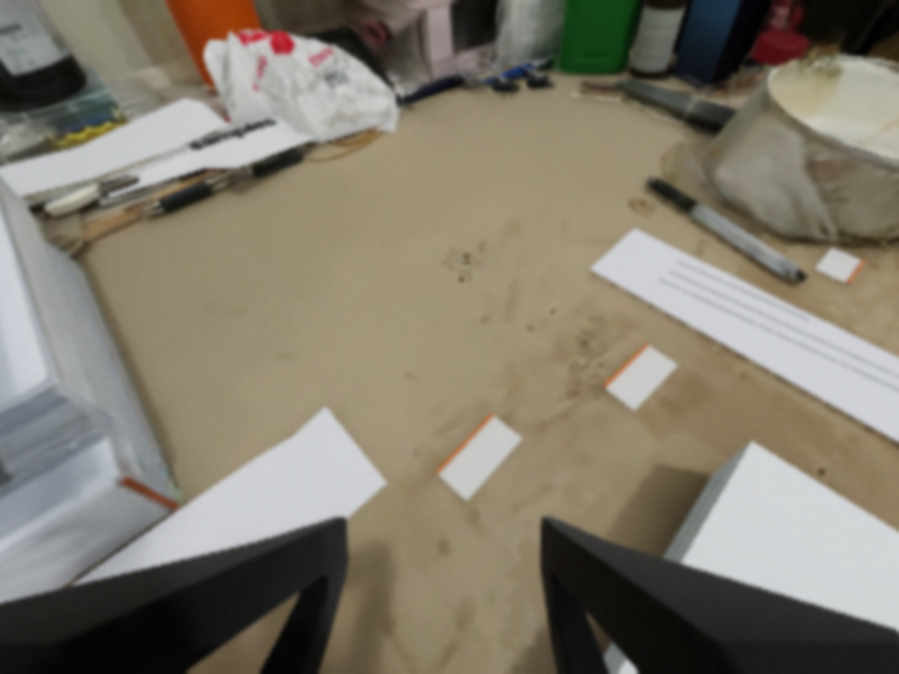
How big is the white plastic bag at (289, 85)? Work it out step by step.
Physical size: about 16.7 cm
Opposite edges: (208, 70), (395, 105)
Apparent size = sqrt((395 - 208)^2 + (105 - 70)^2) = 190 px
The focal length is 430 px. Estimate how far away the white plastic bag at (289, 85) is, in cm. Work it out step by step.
Depth = focal length * physical size / apparent size = 430 * 16.7 / 190 = 37.8 cm
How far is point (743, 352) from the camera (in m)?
0.23
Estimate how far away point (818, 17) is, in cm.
36.4
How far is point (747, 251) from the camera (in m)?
0.28
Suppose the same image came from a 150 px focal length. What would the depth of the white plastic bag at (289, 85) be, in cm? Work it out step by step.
Depth = focal length * physical size / apparent size = 150 * 16.7 / 190 = 13.2 cm
